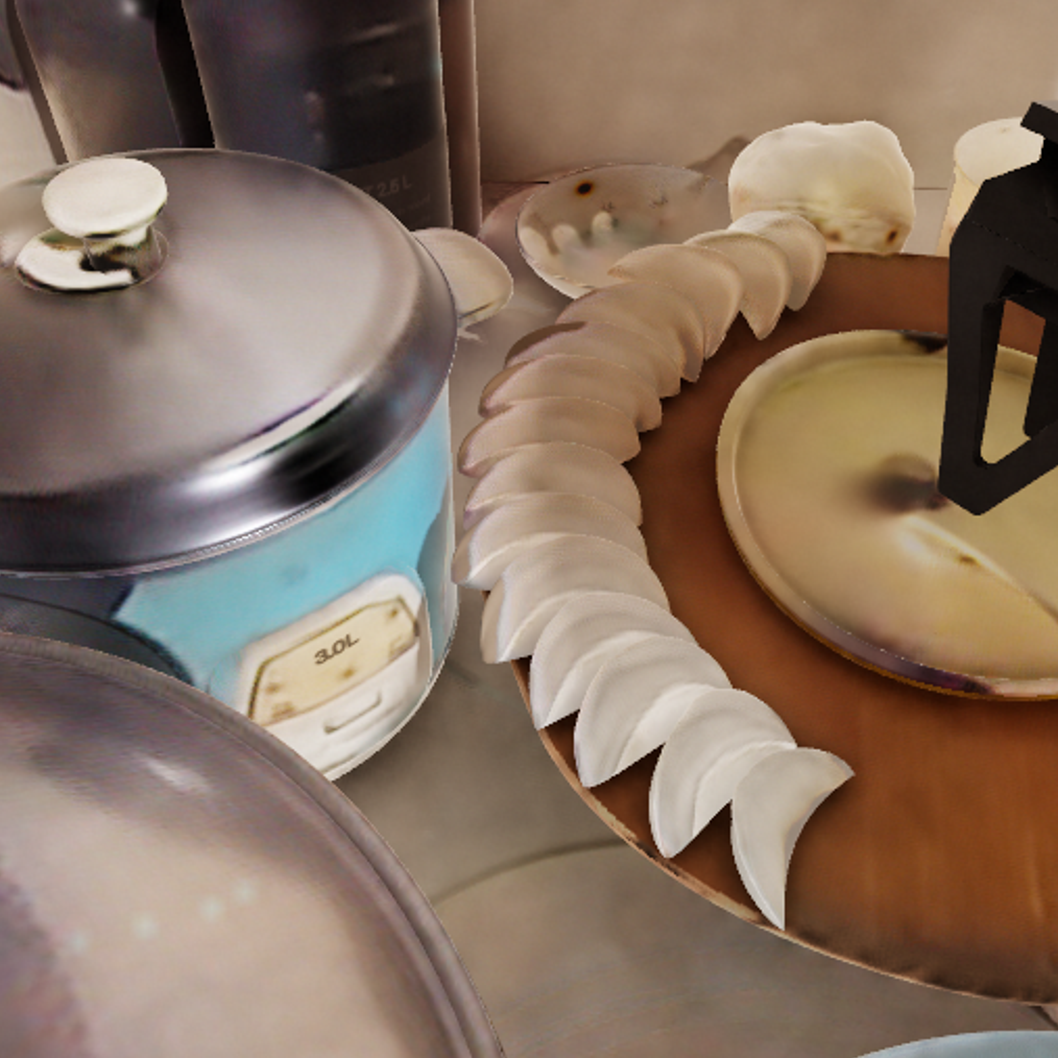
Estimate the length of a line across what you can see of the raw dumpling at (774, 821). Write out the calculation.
Physical size ≈ 5.1 cm
Opposite edges: (746, 886), (807, 749)
Apparent size = √((807 − 746)² + (886 − 749)²) = 150 px
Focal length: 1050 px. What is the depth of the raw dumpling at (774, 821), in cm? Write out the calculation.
Depth = focal length × physical size ÷ apparent size = 1050 × 5.1 ÷ 150 = 35.7 cm
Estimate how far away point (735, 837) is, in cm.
33.5
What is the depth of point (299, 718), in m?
0.428
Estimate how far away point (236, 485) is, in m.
0.348
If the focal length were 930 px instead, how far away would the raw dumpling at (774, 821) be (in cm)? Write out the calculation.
Depth = focal length × physical size ÷ apparent size = 930 × 5.1 ÷ 150 = 31.6 cm
